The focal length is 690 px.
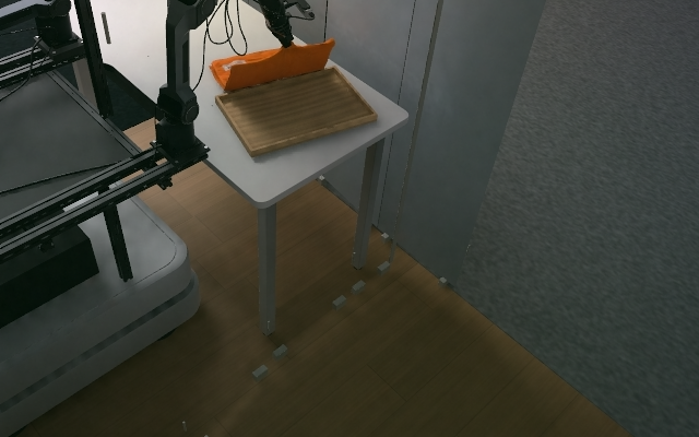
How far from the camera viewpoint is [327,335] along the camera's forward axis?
96.39 inches

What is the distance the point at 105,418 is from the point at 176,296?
43.3 cm

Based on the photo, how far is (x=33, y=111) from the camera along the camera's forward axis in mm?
1974

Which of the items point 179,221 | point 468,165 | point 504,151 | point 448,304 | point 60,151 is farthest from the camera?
point 504,151

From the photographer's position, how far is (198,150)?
6.153 feet

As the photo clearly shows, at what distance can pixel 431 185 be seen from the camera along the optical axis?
7.904 ft

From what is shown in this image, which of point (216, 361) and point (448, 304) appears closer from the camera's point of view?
point (216, 361)

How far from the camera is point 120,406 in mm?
2204

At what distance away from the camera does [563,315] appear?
2.59m

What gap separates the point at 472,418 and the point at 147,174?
129.6 cm

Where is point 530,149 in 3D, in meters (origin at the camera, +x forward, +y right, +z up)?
(3.230, 0.842, 0.323)

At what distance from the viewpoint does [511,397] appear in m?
2.34

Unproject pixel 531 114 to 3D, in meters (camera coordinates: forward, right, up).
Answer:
(3.412, 0.895, 0.513)

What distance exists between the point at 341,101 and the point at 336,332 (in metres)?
0.83

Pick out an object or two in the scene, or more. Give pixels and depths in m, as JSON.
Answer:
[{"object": "wooden tray", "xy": [358, 96], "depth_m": 2.136}, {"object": "orange towel", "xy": [297, 62], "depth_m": 2.093}]

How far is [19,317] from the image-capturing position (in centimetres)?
198.4

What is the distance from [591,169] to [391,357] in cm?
141.0

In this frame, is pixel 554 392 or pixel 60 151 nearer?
pixel 60 151
